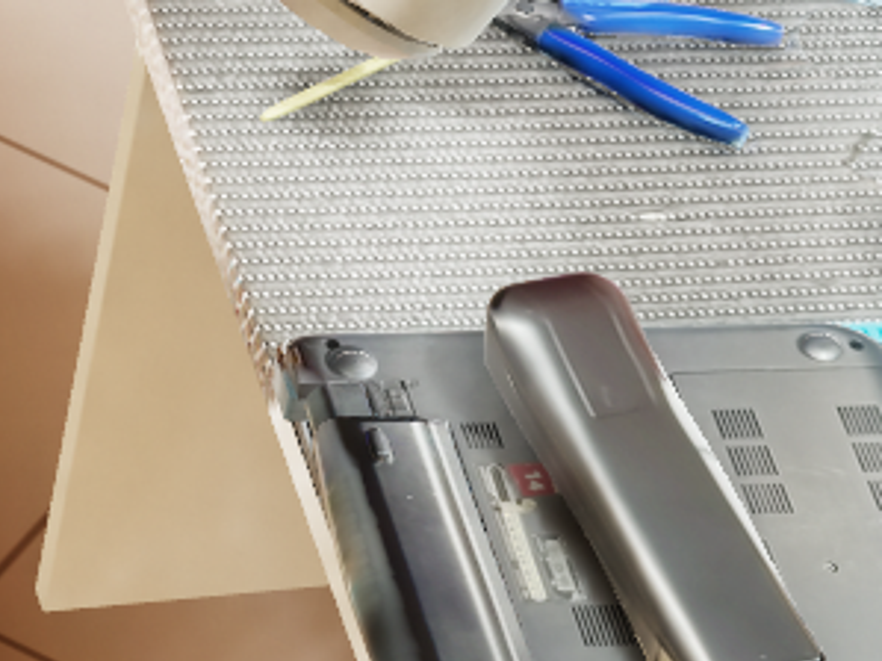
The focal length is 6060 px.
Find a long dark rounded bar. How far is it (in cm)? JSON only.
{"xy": [609, 405], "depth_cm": 219.6}
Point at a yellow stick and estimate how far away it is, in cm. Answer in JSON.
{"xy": [275, 110], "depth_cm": 238.2}
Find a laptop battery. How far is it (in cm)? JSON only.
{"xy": [382, 467], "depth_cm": 218.9}
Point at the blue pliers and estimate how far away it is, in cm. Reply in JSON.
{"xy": [703, 119], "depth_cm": 240.6}
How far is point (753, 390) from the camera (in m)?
2.256
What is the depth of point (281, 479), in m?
3.181
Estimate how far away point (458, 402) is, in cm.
222.6
